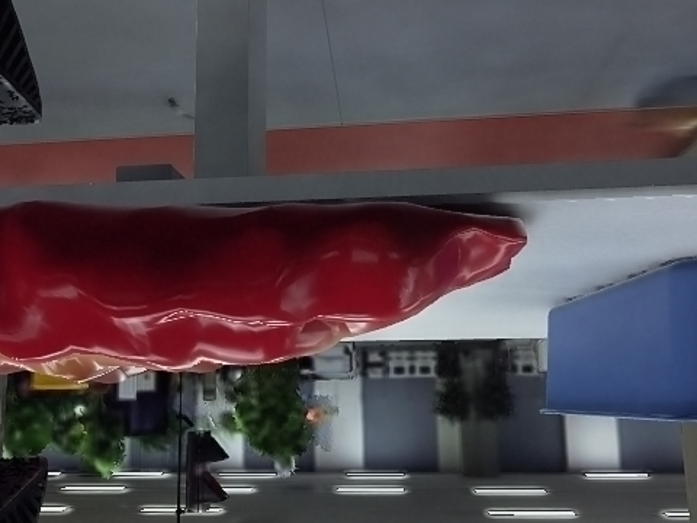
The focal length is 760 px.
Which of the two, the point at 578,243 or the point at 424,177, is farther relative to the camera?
the point at 578,243

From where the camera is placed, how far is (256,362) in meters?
0.248

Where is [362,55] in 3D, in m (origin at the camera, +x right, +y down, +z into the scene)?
(0.035, -0.532, 1.969)

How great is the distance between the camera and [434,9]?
1739 mm

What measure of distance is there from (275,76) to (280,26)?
0.954 feet

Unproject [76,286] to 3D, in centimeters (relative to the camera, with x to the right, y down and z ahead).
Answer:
(-7.4, 0.7, 20.1)

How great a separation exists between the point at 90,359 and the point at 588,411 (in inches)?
11.61

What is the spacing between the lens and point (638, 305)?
38.5 cm

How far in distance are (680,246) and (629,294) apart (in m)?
0.073

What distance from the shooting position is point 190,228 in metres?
0.210

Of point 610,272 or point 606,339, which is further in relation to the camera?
point 606,339

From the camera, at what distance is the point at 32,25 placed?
1735mm

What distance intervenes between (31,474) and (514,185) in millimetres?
171

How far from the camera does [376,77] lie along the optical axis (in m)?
2.112

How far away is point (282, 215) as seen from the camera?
21.2cm

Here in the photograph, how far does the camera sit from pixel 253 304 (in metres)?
0.212

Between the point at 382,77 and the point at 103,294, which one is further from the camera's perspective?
the point at 382,77
